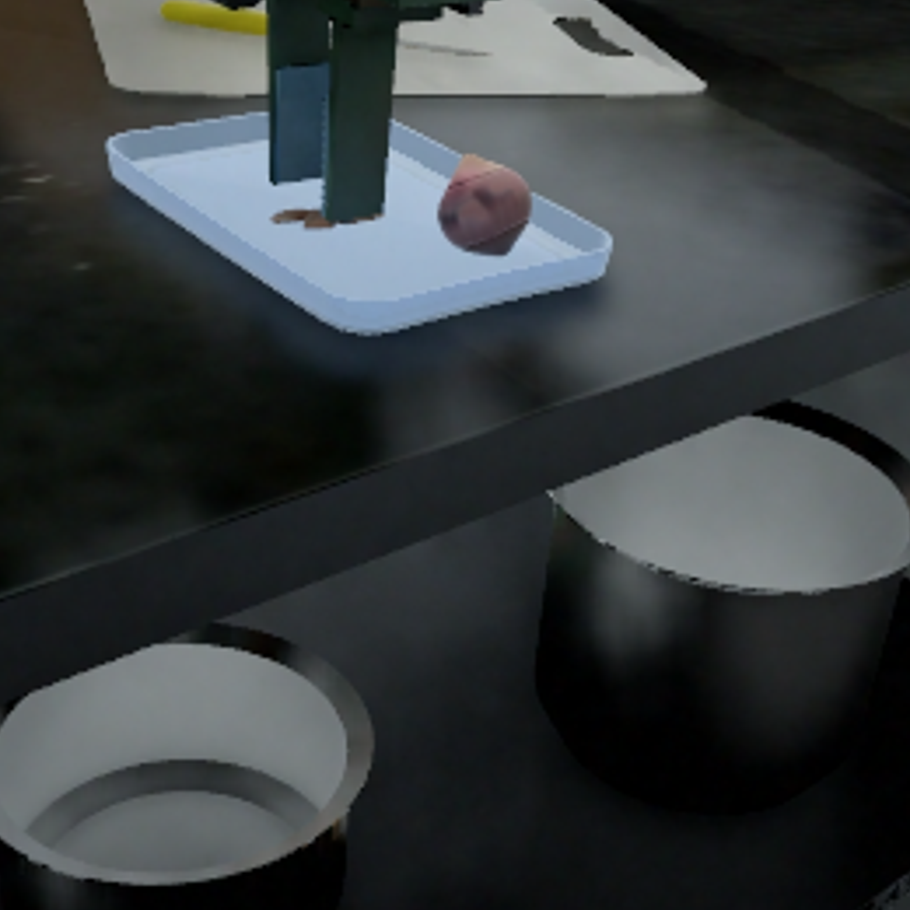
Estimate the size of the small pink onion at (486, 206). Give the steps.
Real size: about 3.4 cm
Edge pixels: (464, 251), (506, 168)
Apparent size = sqrt((506 - 464)^2 + (251 - 168)^2) = 93 px
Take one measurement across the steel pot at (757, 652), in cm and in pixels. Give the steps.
Real size: about 21.3 cm
Edge pixels: (550, 536), (878, 661)
Apparent size = sqrt((878 - 550)^2 + (661 - 536)^2) = 351 px
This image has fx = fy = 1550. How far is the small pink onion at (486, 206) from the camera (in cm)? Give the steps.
Distance = focal length * real size / apparent size = 1550 * 3.4 / 93 = 56.7 cm
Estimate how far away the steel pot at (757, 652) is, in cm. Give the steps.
Distance = focal length * real size / apparent size = 1550 * 21.3 / 351 = 94.1 cm
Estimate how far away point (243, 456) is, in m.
0.465
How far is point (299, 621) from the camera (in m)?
1.118
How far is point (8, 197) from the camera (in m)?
0.621
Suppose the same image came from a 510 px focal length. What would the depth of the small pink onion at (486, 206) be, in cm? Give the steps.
Distance = focal length * real size / apparent size = 510 * 3.4 / 93 = 18.6 cm
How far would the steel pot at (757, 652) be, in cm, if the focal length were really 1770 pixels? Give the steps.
Distance = focal length * real size / apparent size = 1770 * 21.3 / 351 = 107.4 cm
